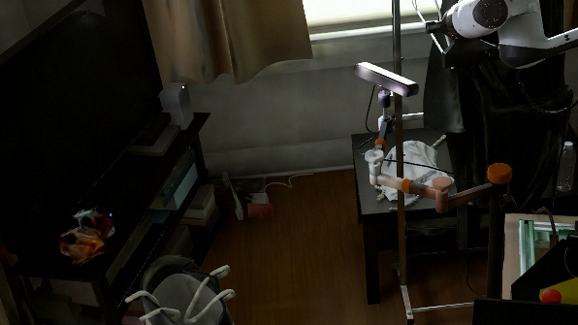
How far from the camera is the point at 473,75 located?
84.80 inches

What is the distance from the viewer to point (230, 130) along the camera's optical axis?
3.60 metres

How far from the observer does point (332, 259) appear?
3143mm

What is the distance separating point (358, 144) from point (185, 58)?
32.00 inches

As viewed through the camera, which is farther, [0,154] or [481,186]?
[0,154]

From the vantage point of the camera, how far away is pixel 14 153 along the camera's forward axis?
2.27 m

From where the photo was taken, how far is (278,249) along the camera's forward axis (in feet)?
10.62

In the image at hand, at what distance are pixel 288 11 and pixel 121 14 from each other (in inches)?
27.10

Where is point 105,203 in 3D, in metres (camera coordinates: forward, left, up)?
(2.707, 0.671, -0.149)

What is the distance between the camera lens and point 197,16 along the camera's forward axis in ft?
9.65

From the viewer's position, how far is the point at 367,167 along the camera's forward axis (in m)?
2.89

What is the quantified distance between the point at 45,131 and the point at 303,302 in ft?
3.96

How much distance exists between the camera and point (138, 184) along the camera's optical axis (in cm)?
279.1

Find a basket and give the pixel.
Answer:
[177, 306]

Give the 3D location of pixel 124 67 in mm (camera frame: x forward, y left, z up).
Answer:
(2785, 618, 357)

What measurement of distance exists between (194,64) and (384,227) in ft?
3.41

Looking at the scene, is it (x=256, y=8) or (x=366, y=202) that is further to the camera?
(x=256, y=8)

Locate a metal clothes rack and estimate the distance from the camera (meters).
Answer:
(400,256), 2.710 meters

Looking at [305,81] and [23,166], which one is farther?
[305,81]
